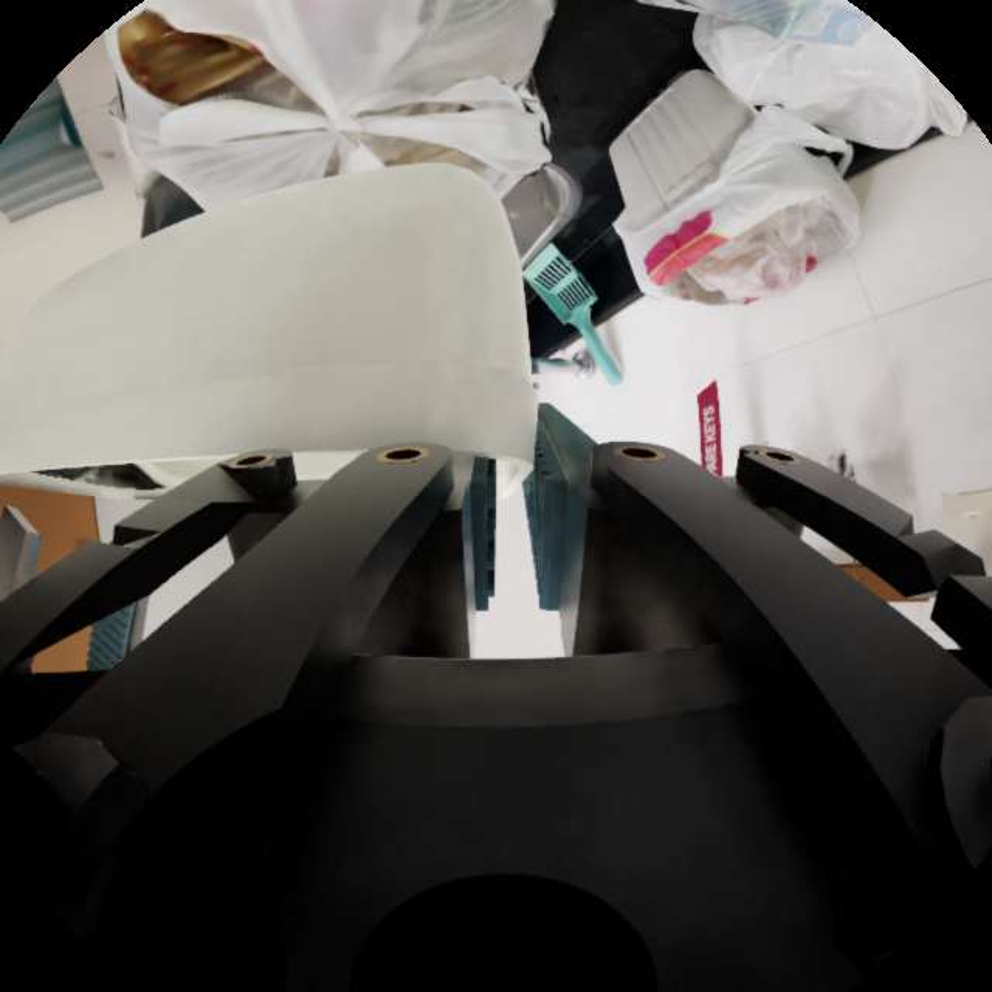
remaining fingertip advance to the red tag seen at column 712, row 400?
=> About 12.3 inches.
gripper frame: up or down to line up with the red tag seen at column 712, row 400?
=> Move down.
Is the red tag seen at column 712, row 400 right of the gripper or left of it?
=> Right, judging by the image.
